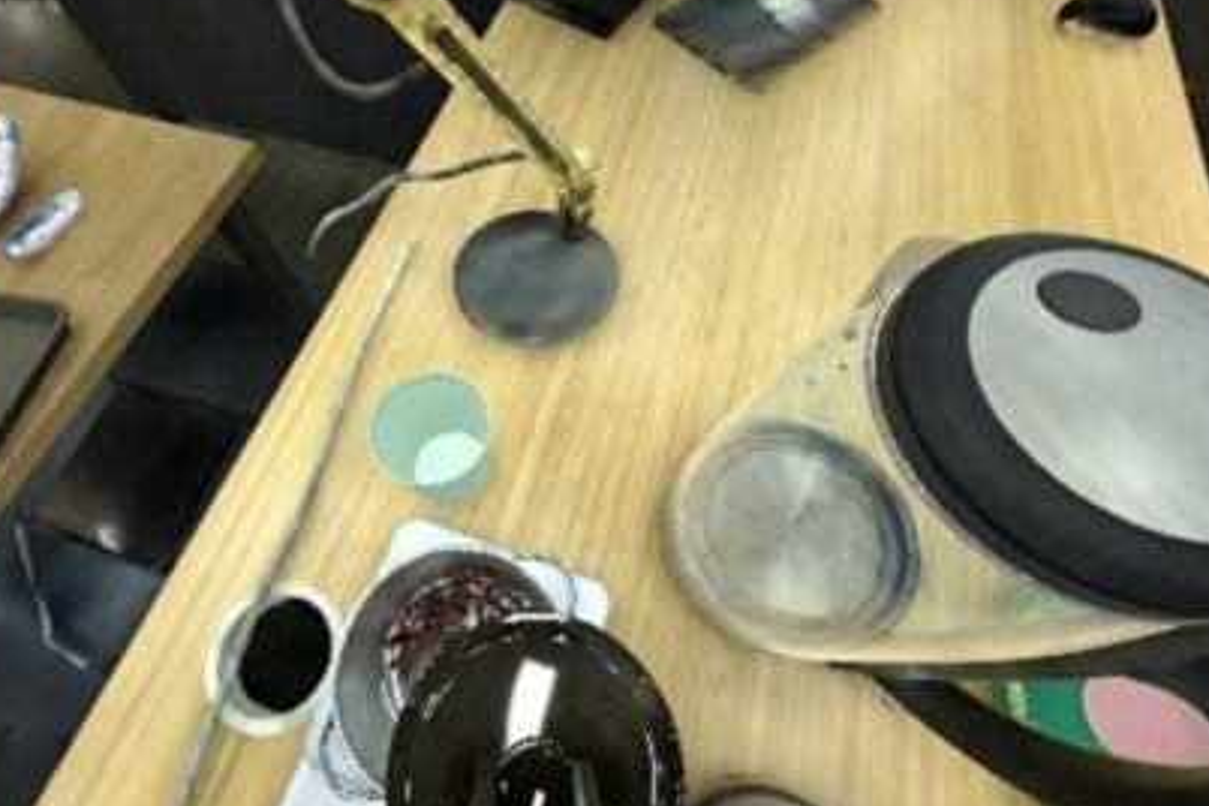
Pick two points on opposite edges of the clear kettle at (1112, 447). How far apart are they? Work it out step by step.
True size ≈ 21.7 cm
Edges: (954, 748), (1204, 274)
Apparent size = √((1204 − 954)² + (748 − 274)²) = 536 px
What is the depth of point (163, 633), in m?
0.33
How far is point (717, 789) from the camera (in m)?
0.28
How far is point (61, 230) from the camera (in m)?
0.58
